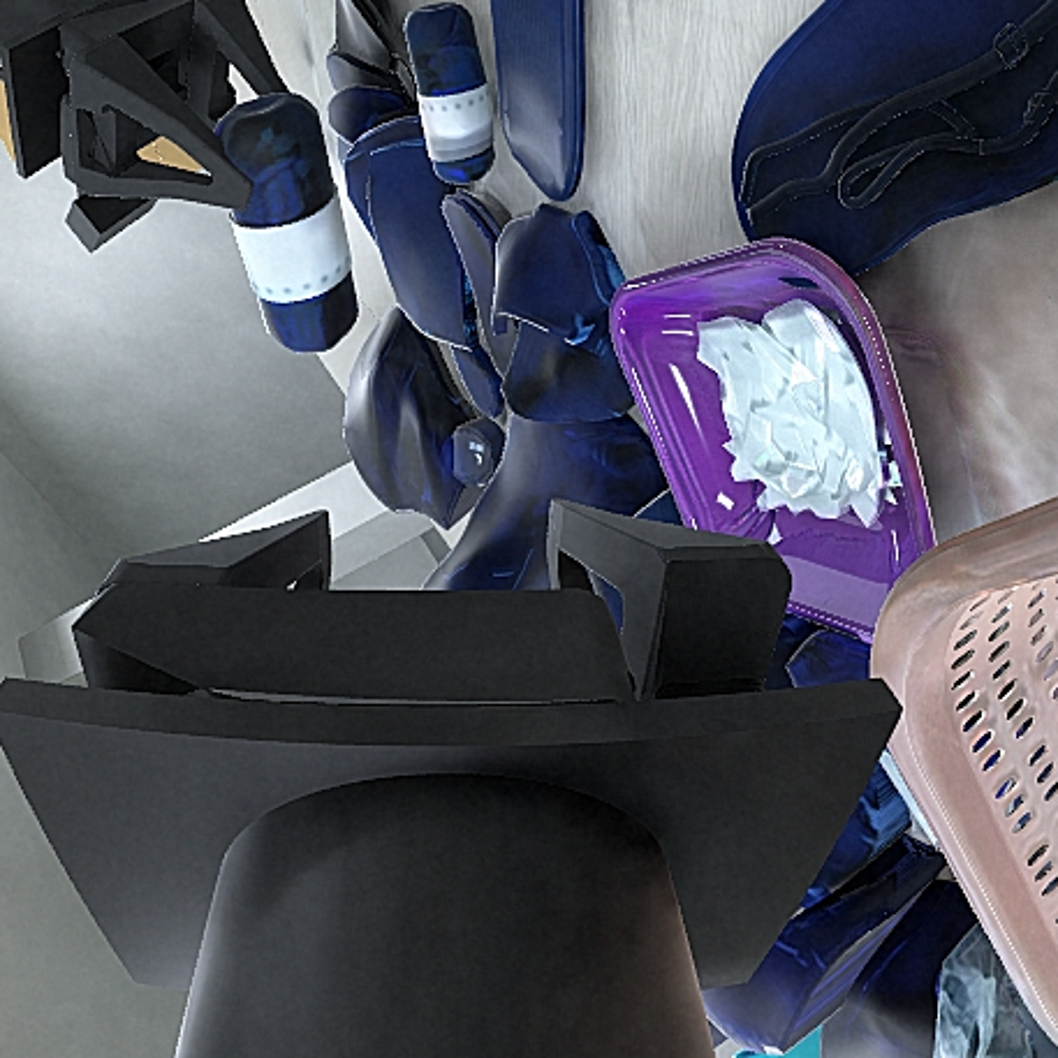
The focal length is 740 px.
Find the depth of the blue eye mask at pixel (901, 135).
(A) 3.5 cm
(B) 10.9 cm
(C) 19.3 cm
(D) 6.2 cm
C
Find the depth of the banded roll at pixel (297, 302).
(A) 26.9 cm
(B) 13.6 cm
A
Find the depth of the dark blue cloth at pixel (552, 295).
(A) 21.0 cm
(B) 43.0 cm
B
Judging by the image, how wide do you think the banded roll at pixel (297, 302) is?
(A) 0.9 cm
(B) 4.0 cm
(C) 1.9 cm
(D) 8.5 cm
B
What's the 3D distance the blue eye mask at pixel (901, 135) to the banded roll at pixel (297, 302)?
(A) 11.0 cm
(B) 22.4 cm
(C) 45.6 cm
B
